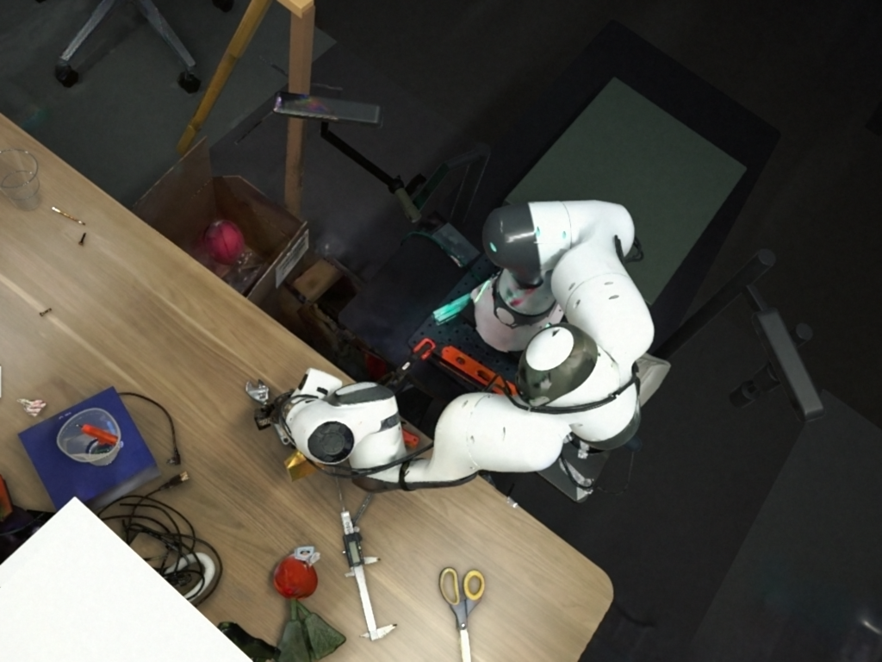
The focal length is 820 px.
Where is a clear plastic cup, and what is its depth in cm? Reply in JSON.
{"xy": [18, 171], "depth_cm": 170.4}
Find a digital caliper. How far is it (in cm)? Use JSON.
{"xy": [349, 545], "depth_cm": 154.4}
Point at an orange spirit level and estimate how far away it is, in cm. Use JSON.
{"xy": [481, 380], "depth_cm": 159.9}
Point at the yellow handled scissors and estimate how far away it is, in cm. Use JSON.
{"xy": [462, 612], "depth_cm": 153.4}
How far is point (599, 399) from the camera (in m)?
1.08
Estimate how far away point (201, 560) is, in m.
1.49
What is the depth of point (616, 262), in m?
1.22
